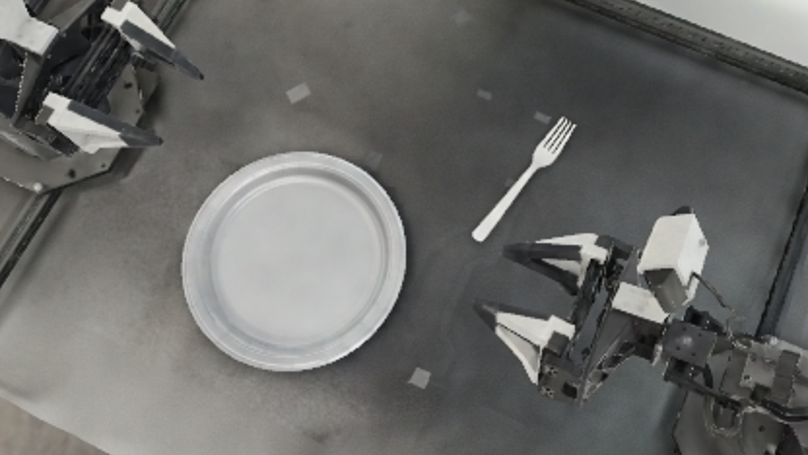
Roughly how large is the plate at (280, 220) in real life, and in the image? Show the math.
True span ≈ 26.2 cm
Edge pixels: (183, 261), (405, 261)
Apparent span = 405 − 183 = 222 px
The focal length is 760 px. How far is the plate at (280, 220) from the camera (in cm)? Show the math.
Distance from the camera = focal length × true span / apparent span = 760 × 26.2 / 222 = 89.7 cm
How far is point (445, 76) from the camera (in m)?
0.977
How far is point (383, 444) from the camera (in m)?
0.848
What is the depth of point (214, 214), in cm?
91.2
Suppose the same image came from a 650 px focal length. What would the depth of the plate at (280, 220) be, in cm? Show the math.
Distance from the camera = focal length × true span / apparent span = 650 × 26.2 / 222 = 76.7 cm
